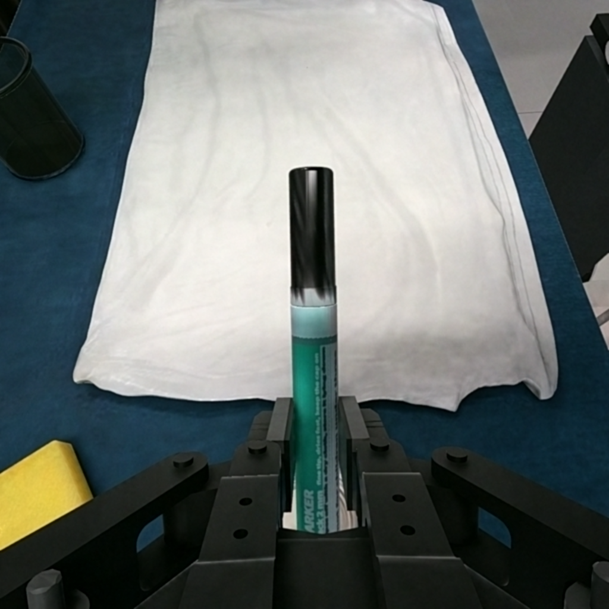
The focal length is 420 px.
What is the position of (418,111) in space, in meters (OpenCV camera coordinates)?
(0.119, -0.202, 0.440)

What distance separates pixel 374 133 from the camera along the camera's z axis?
42.9 cm

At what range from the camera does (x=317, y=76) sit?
0.47 meters

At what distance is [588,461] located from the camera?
296 mm

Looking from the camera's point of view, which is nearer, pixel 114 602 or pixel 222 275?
pixel 114 602

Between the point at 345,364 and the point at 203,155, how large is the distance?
261 mm

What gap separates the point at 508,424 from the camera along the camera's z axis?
12.17 inches

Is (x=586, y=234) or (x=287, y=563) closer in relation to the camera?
(x=287, y=563)

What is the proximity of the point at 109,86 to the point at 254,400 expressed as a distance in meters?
0.42

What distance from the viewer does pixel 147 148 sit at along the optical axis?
17.18 inches

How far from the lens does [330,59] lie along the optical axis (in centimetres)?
48.4

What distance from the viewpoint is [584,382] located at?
0.32 meters

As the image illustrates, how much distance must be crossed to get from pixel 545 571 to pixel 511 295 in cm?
29.8

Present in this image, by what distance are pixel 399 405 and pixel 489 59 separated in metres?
0.42

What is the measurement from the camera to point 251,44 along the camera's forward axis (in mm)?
504

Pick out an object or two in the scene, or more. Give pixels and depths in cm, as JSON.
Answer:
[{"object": "green marker", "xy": [316, 341], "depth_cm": 13.8}]

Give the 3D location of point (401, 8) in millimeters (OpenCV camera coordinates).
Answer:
(120, -367, 520)

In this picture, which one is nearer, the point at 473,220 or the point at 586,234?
the point at 473,220
